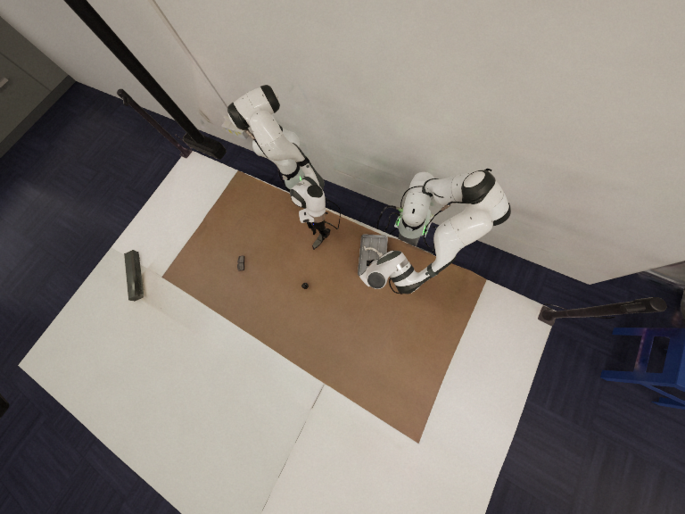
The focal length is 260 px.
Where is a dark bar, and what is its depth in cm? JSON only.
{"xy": [136, 274], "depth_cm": 150.4}
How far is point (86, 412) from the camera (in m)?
1.329
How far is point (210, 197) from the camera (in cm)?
165.2
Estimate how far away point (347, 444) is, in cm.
112.9
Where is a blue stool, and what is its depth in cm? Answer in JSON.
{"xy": [675, 377], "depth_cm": 127.1}
